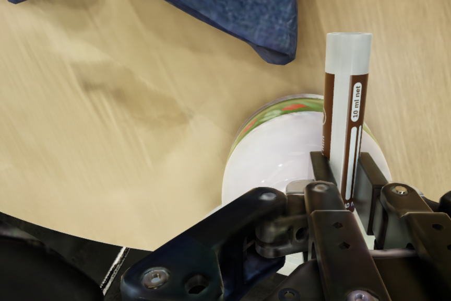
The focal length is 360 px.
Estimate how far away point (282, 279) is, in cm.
126.6
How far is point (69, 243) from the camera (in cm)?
125.1
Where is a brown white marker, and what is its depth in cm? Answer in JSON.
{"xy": [345, 75], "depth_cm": 14.2}
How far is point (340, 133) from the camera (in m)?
0.150
